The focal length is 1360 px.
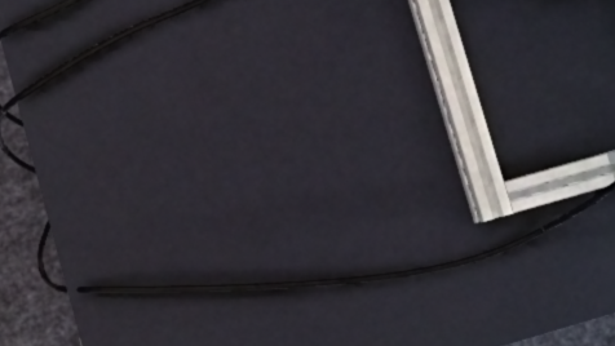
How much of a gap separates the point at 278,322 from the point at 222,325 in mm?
34

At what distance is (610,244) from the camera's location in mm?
880

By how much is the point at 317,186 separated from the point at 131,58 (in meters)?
0.140

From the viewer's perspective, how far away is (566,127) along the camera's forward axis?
881mm

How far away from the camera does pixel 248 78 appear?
84.7cm

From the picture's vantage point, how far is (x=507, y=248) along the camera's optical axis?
2.826 feet

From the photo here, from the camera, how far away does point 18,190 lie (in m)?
1.474

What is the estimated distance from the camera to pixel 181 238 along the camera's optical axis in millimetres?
833

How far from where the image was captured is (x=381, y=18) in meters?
0.865

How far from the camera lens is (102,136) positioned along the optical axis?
0.829m

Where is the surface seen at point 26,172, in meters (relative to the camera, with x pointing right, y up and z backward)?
(-0.309, 0.000, -1.477)

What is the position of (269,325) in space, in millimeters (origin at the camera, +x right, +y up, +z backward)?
(-24, -94, -838)

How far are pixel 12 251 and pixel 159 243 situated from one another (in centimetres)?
68.0

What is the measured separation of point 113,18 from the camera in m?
0.835

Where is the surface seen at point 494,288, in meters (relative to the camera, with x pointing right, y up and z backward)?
(0.115, -0.072, -0.865)
